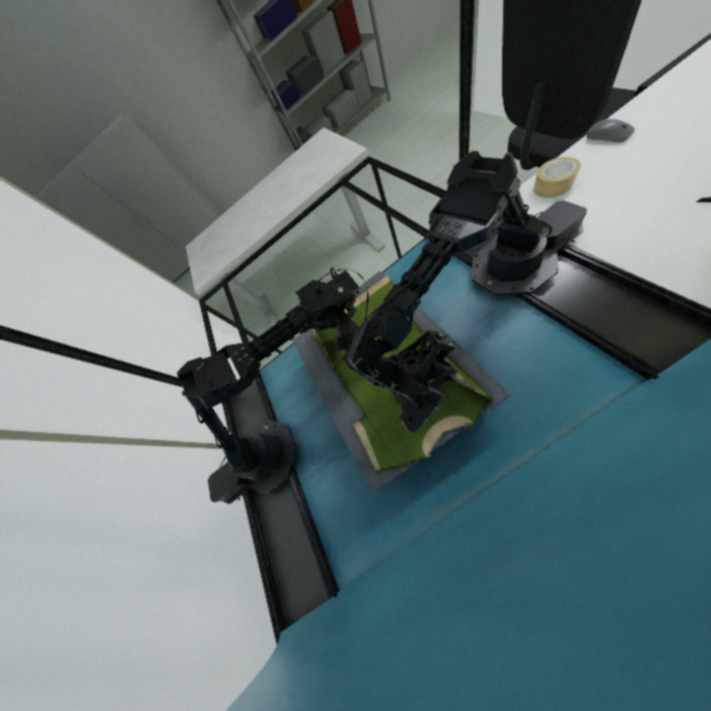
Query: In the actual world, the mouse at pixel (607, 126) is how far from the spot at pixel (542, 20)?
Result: 47.5 cm
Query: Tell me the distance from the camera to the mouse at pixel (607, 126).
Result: 71.9 cm
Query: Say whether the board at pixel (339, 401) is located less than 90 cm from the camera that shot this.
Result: Yep
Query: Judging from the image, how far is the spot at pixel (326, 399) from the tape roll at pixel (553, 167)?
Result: 100.6 cm
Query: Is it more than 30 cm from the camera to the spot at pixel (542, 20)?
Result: Yep
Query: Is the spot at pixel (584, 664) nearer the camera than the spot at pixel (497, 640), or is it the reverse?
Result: The spot at pixel (584, 664)
